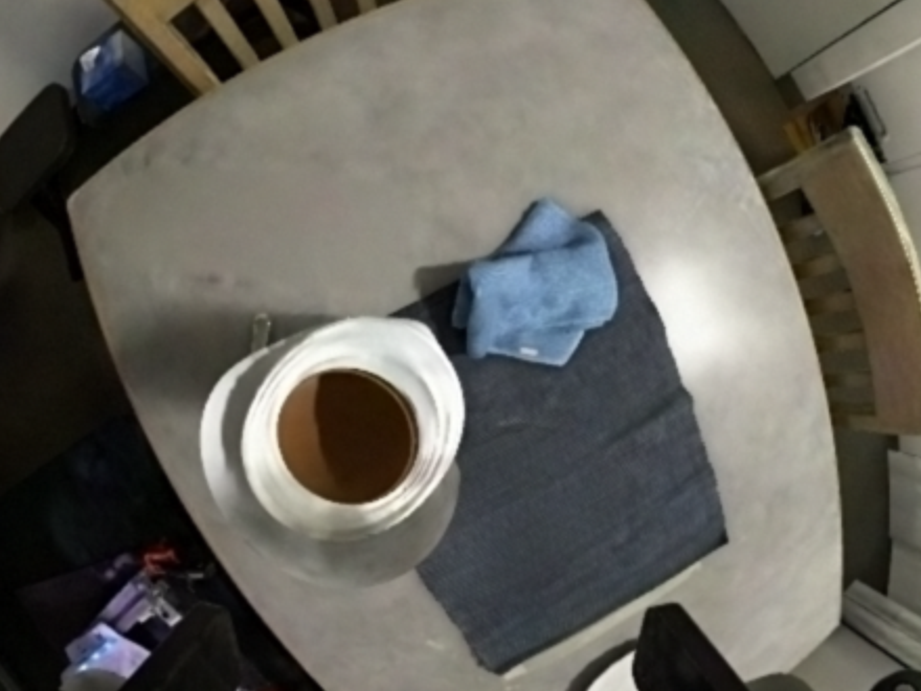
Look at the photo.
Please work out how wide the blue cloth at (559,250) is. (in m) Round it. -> 0.11 m
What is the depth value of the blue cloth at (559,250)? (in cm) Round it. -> 36 cm
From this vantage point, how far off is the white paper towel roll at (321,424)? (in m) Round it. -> 0.16 m
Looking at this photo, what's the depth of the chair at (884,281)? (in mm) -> 338 mm
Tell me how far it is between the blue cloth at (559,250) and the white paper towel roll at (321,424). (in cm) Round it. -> 27 cm
